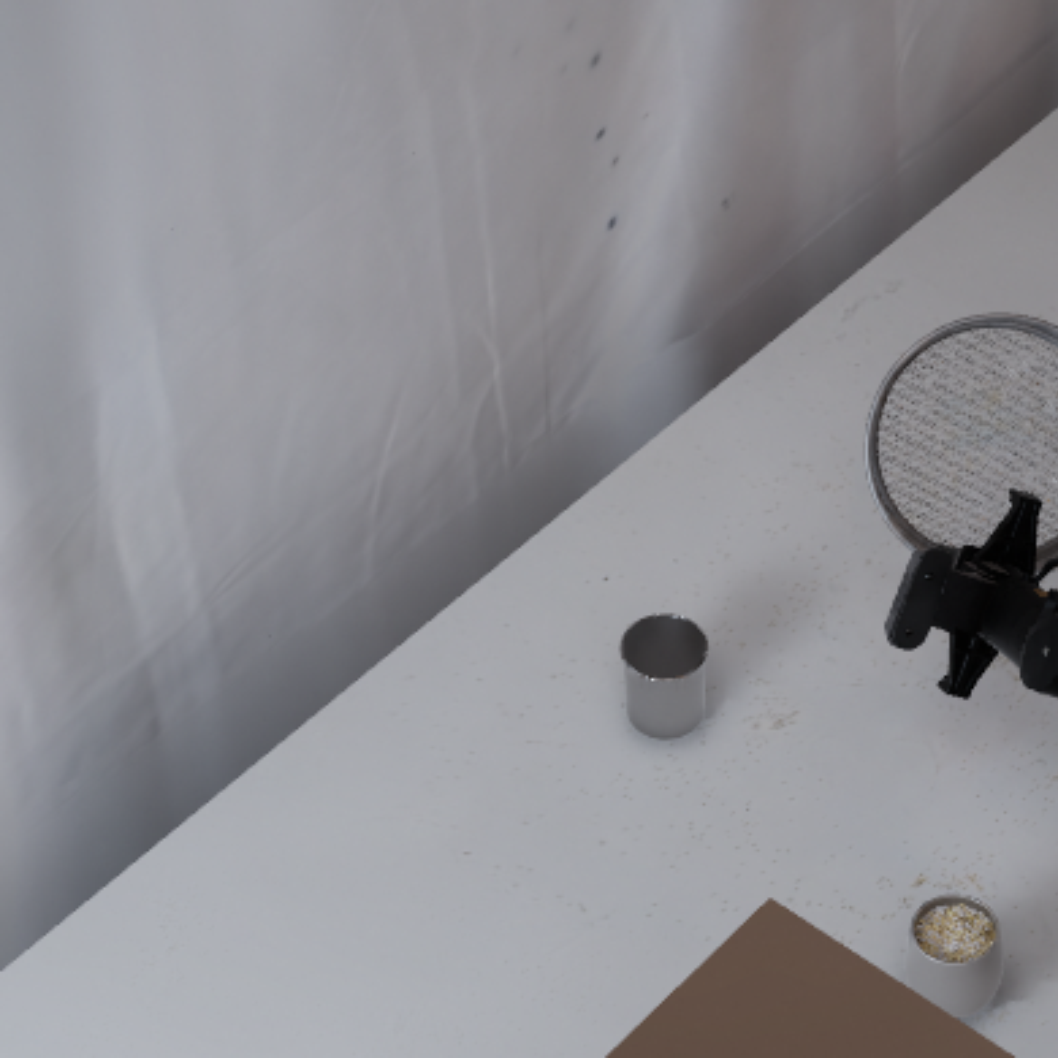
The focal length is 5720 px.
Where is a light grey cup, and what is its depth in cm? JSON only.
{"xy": [975, 988], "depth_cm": 430.9}
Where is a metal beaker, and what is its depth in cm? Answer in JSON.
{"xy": [674, 663], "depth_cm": 455.0}
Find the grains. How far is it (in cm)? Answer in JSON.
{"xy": [961, 942], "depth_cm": 431.1}
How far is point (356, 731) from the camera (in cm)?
453.2
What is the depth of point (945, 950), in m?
4.31
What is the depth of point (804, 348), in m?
4.81
